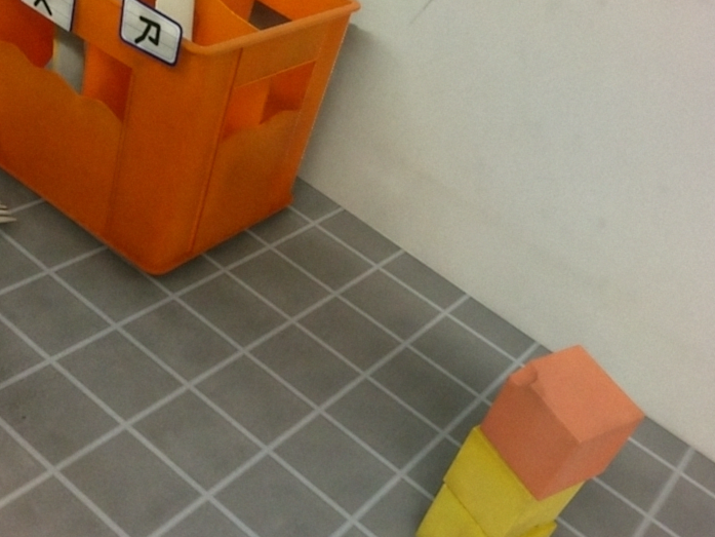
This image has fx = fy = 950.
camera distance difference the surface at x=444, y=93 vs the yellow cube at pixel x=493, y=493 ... 0.160 metres
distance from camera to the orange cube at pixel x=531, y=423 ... 0.337 metres
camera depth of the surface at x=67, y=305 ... 0.442 metres
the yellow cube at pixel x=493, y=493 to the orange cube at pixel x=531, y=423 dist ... 0.038 metres
